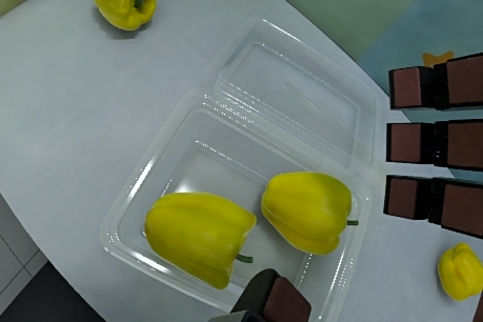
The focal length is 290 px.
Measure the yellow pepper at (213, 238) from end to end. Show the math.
Physical span ≈ 9.6 cm
Edges: (153, 204), (252, 261)
Span in pixels = √((252 - 153)² + (261 - 204)²) = 114 px
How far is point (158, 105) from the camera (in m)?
0.310
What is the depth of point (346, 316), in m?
0.291
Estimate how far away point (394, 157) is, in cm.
17.1
